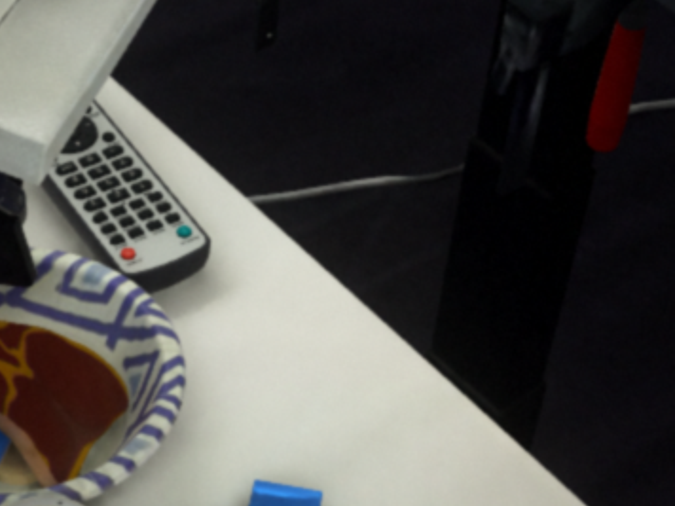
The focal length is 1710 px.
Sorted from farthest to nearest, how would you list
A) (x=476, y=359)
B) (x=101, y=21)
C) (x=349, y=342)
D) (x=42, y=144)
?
(x=476, y=359)
(x=349, y=342)
(x=101, y=21)
(x=42, y=144)

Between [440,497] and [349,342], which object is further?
[349,342]

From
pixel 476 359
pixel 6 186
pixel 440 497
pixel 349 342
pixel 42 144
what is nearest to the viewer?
pixel 42 144

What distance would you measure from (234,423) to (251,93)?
134.1 cm

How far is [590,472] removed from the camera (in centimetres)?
171.8

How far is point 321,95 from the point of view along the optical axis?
2091mm

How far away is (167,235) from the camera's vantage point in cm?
82.2

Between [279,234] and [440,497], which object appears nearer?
[440,497]

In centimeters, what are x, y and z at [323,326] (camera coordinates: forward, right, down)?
(81.7, -0.7, 3.5)

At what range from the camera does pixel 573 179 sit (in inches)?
42.94

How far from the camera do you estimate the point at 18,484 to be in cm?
73.4

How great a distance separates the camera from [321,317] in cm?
82.1

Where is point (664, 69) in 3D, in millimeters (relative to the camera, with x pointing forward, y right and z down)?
(2181, 417, -234)

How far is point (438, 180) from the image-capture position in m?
2.001

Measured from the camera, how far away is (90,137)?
0.864 meters

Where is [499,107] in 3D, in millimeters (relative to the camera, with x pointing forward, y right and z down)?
(1077, 102, -92)

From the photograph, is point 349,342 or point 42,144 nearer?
point 42,144

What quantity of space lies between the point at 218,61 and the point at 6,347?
4.677ft

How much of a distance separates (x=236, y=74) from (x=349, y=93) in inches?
5.62

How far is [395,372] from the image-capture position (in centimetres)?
80.1

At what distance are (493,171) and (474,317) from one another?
13.5cm

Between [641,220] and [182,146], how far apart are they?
1167mm

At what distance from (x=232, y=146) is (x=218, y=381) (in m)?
1.241
